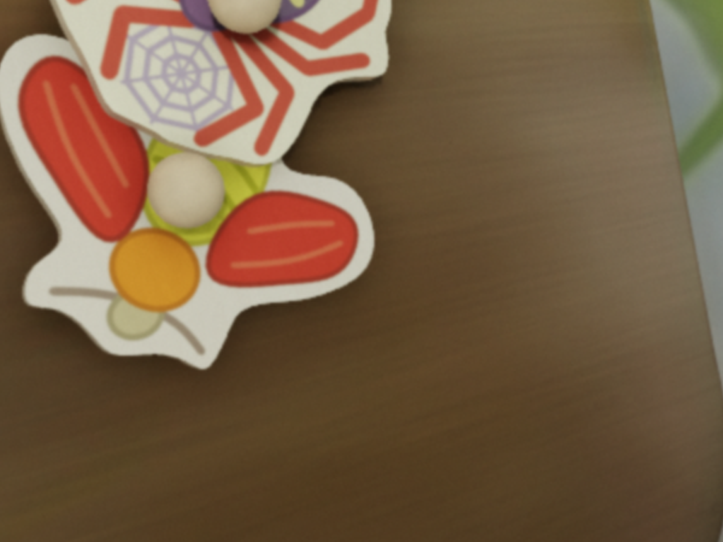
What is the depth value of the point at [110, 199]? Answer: 14.6 cm.
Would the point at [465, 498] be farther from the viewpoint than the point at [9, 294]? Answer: Yes
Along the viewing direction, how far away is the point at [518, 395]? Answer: 18.8 cm.
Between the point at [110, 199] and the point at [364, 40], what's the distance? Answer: Approximately 5.8 cm.
